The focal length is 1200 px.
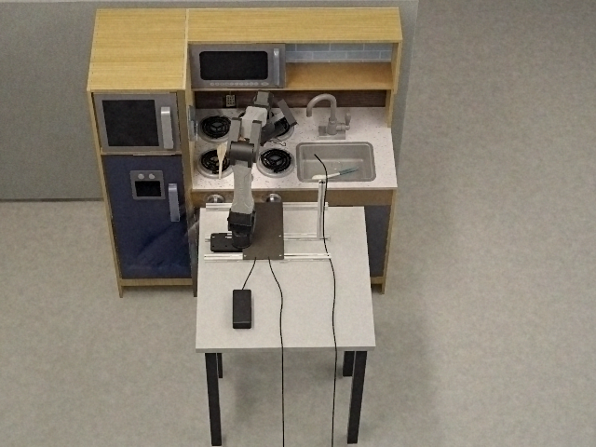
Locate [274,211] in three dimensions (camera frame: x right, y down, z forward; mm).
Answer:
(-77, -38, 3906)

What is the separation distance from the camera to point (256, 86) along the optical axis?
3971mm

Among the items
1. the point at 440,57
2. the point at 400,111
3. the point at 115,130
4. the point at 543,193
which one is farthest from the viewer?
the point at 440,57

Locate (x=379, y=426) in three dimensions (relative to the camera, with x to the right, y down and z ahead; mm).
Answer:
(280, 699, 4125)

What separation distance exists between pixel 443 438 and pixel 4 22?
2.050 m

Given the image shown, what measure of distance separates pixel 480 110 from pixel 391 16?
133.5 cm

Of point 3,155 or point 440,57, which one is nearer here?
point 3,155

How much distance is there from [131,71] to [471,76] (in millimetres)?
2023

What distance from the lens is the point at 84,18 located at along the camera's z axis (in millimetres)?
4035

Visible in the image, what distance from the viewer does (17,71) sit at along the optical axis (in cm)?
420.8

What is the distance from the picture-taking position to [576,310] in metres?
4.461

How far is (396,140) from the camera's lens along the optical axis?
4.529m

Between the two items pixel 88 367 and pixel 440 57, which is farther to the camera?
pixel 440 57

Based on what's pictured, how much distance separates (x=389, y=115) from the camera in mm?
4163

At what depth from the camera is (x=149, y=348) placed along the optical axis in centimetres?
431.7

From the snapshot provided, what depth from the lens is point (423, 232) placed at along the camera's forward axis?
4693mm

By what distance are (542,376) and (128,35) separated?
1868mm
